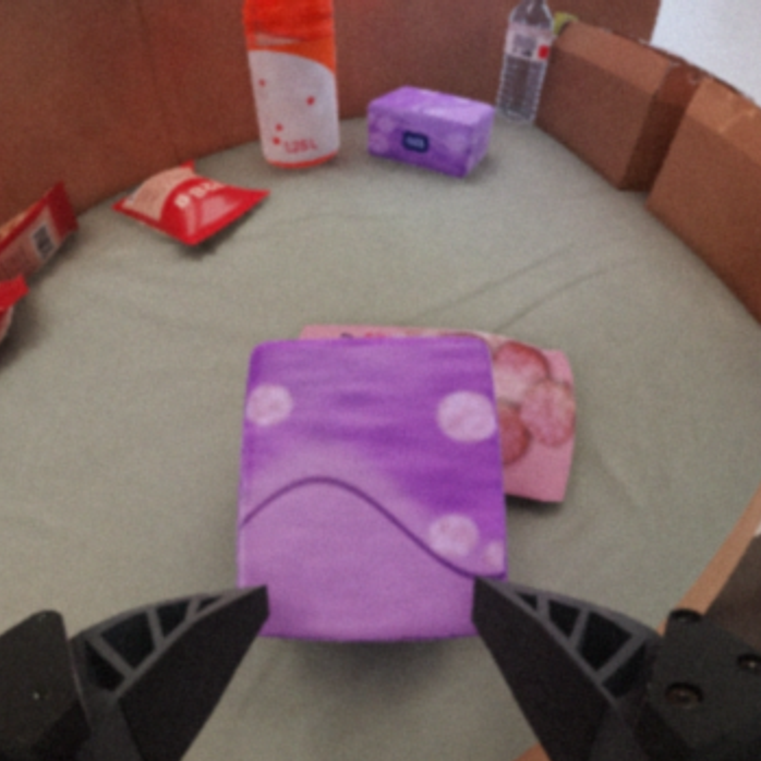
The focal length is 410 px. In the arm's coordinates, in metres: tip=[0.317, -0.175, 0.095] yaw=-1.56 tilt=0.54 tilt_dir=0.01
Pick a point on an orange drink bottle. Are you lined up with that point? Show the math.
Orange drink bottle: at (304, 94)
Spot straight below the gripper: (369, 605)
Offset right in the image ≈ -0.061 m
Offset up in the image ≈ 0.428 m
Image right, in the arm's axes = (cos(yaw), sin(yaw)) = (cos(-1.56), sin(-1.56)) = (0.011, -1.000)
Image up, in the arm's axes = (-sin(yaw), cos(yaw)) = (1.000, 0.011)
Move = offset right * image right + offset up * image up = -0.061 * (0.011, -1.000) + 0.428 * (1.000, 0.011) = (0.427, 0.066) m
New position = tip + move = (0.317, -0.175) + (0.427, 0.066) = (0.744, -0.109) m
Length of the move = sqrt(0.427^2 + 0.066^2) = 0.432 m
Lined up (within 0.02 m)? 0.432 >= 0.02, so no
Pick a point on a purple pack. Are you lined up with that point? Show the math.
Purple pack: at (454, 147)
Spot straight below the gripper: (369, 605)
Offset right in the image ≈ 0.089 m
Offset up in the image ≈ 0.406 m
Image right, in the arm's axes = (cos(yaw), sin(yaw)) = (cos(-1.56), sin(-1.56)) = (0.011, -1.000)
Image up, in the arm's axes = (-sin(yaw), cos(yaw)) = (1.000, 0.011)
Move = offset right * image right + offset up * image up = 0.089 * (0.011, -1.000) + 0.406 * (1.000, 0.011) = (0.407, -0.085) m
New position = tip + move = (0.317, -0.175) + (0.407, -0.085) = (0.724, -0.260) m
Length of the move = sqrt(0.407^2 + (-0.085)^2) = 0.416 m
Lined up (within 0.02 m)? 0.416 >= 0.02, so no
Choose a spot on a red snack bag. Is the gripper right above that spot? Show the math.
Red snack bag: at (162, 206)
Spot straight below the gripper: (369, 605)
Offset right in the image ≈ -0.195 m
Offset up in the image ≈ 0.327 m
Image right, in the arm's axes = (cos(yaw), sin(yaw)) = (cos(-1.56), sin(-1.56)) = (0.011, -1.000)
Image up, in the arm's axes = (-sin(yaw), cos(yaw)) = (1.000, 0.011)
Move = offset right * image right + offset up * image up = -0.195 * (0.011, -1.000) + 0.327 * (1.000, 0.011) = (0.325, 0.199) m
New position = tip + move = (0.317, -0.175) + (0.325, 0.199) = (0.642, 0.024) m
Length of the move = sqrt(0.325^2 + 0.199^2) = 0.381 m
Lined up (within 0.02 m)? 0.381 >= 0.02, so no
